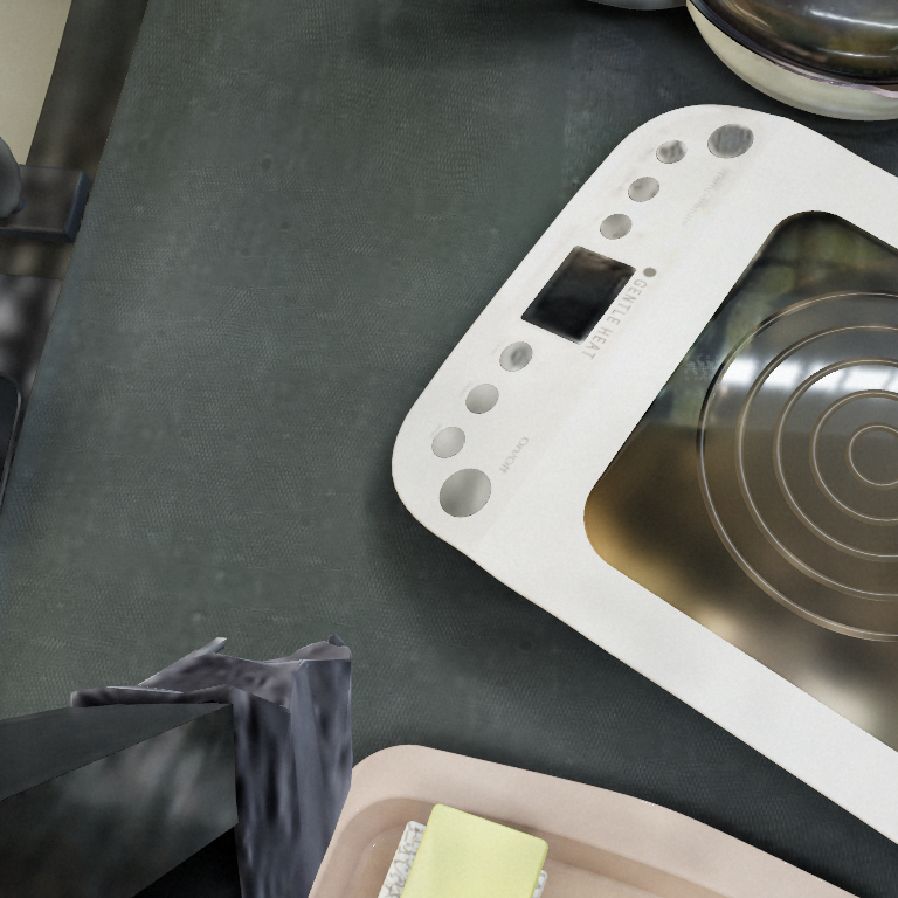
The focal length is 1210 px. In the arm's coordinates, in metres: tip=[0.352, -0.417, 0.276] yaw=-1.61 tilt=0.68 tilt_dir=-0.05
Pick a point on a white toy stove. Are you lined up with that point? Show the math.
White toy stove: pixel (674, 345)
Spot straight below the gripper: (615, 797)
Offset right in the image ≈ 0.015 m
Offset up in the image ≈ 0.112 m
Image right, in the arm's axes = (cos(yaw), sin(yaw)) = (cos(-1.61), sin(-1.61)) = (-0.039, -0.999)
Image up, in the arm's axes = (-sin(yaw), cos(yaw)) = (0.999, -0.039)
Move = offset right × image right + offset up × image up = 0.015 × (-0.039, -0.999) + 0.112 × (0.999, -0.039) = (0.111, -0.019) m
Target = tip + move = (0.352, -0.417) + (0.111, -0.019) = (0.463, -0.436) m
Distance to move = √(0.111² + (-0.019)²) = 0.113 m
Lined up (within 0.02 m)? 0.113 ≥ 0.02, so no
